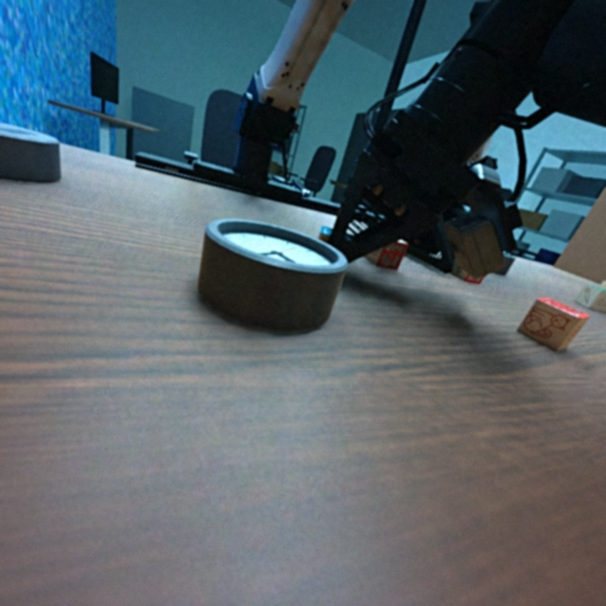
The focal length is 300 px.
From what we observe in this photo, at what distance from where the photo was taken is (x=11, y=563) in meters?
0.049

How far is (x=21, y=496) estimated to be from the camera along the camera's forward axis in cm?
5.8

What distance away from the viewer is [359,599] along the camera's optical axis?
0.058m

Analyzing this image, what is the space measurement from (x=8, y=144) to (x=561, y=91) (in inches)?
14.29

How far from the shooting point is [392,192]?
0.630ft

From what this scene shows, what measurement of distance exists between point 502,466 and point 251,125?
1.740 feet

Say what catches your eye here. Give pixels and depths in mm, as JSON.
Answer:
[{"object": "block", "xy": [543, 315], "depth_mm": 226}, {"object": "clock", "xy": [259, 294], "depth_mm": 128}]

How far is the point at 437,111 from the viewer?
0.182 meters

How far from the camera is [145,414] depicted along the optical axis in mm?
81

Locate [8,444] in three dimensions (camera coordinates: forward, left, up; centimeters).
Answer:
(6.5, 6.5, -3.1)

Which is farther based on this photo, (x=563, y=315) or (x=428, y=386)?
(x=563, y=315)

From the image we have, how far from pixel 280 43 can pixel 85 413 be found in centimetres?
51.0

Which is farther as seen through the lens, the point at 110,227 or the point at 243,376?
the point at 110,227

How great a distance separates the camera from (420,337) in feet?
0.585

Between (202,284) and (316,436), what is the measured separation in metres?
0.090

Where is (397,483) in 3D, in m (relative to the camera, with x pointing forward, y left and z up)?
(0.083, -0.027, -0.051)

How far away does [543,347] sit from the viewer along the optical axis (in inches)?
8.77

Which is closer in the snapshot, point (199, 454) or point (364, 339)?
point (199, 454)
